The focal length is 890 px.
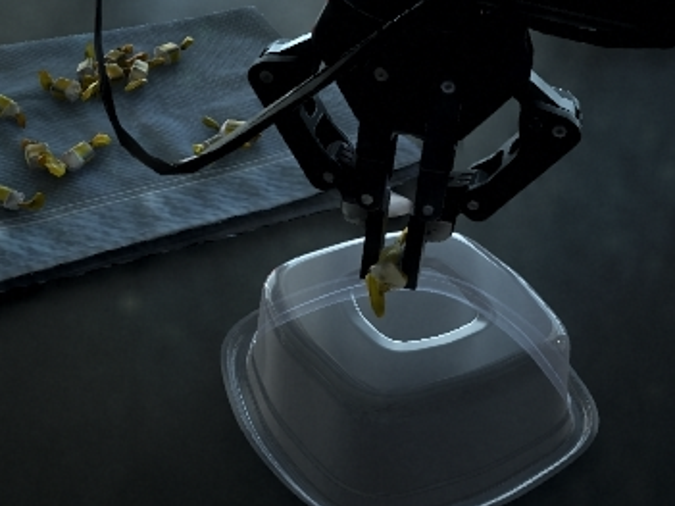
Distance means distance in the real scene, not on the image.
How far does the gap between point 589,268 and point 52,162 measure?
36.5 cm

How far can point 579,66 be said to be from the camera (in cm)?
84.8

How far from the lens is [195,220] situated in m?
0.582

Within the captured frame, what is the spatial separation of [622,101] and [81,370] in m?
0.535

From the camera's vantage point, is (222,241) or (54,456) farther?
(222,241)

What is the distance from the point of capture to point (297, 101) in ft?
0.695

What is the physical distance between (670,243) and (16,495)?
43.4 cm

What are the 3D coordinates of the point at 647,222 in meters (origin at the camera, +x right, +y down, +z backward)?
(0.220, -0.022, -0.623)

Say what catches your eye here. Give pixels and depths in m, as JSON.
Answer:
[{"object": "sweet", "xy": [391, 262], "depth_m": 0.383}, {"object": "clear container", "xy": [360, 422], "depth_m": 0.386}]

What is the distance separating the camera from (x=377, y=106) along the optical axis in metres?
0.339

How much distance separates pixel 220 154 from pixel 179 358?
277 millimetres

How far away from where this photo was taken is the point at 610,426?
18.06 inches

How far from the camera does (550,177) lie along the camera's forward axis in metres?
0.668

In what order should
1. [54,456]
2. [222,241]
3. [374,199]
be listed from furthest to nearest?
[222,241] → [54,456] → [374,199]

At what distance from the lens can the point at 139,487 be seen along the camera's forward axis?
1.367ft

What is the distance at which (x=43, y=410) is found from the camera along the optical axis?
0.454 meters

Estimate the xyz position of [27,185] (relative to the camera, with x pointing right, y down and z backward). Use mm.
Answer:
(-207, -45, -611)

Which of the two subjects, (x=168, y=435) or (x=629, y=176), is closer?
(x=168, y=435)
